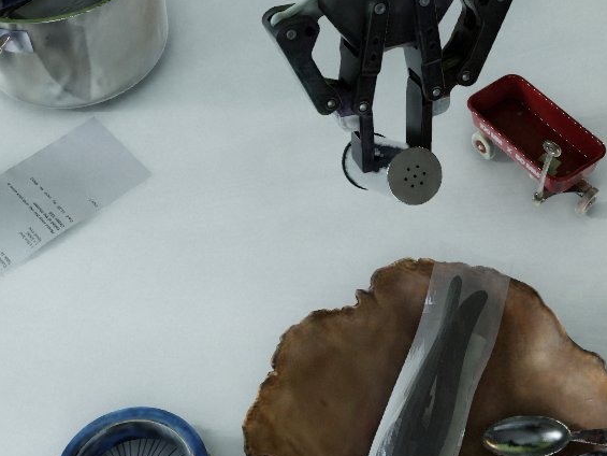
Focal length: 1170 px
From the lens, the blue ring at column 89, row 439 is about 27.9 inches away.
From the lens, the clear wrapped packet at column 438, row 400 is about 27.3 inches away.
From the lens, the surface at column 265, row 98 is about 35.9 inches away.
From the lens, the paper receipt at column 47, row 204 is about 33.8 inches away.
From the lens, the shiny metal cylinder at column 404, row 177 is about 25.2 inches away.
